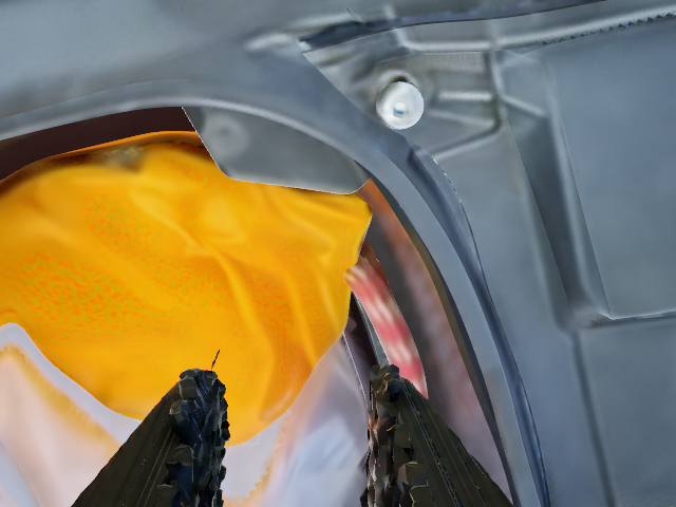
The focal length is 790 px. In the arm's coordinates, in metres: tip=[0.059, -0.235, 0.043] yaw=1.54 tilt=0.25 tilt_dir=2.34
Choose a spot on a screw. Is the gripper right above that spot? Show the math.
Screw: at (402, 114)
Spot straight below the gripper: (211, 127)
Gap right in the picture ≈ 0.042 m
Gap up in the picture ≈ 0.013 m
Picture right, in the arm's axes = (cos(yaw), sin(yaw)) = (cos(1.54), sin(1.54)) = (0.031, 1.000)
Picture up, in the arm's axes = (-sin(yaw), cos(yaw)) = (-1.000, 0.031)
Move = gap right * picture right + gap up * picture up = 0.042 * (0.031, 1.000) + 0.013 * (-1.000, 0.031) = (-0.012, 0.042) m
New position = tip + move = (0.059, -0.235) + (-0.012, 0.042) = (0.047, -0.193) m
Length of the move = sqrt((-0.012)^2 + 0.042^2) = 0.044 m
Lined up (within 0.02 m)? 0.044 >= 0.02, so no
